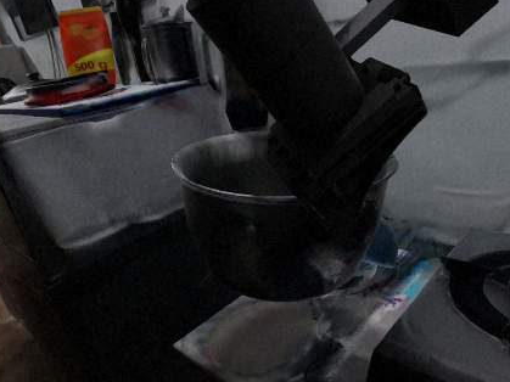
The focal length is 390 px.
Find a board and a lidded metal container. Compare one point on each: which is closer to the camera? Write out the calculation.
Board: at (106, 102), depth ≈ 74.1 cm
Lidded metal container: at (169, 59), depth ≈ 84.4 cm
Depths: 74.1 < 84.4
Answer: board
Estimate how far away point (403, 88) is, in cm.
23.6
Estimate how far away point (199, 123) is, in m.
0.887
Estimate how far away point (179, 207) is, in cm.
89.0
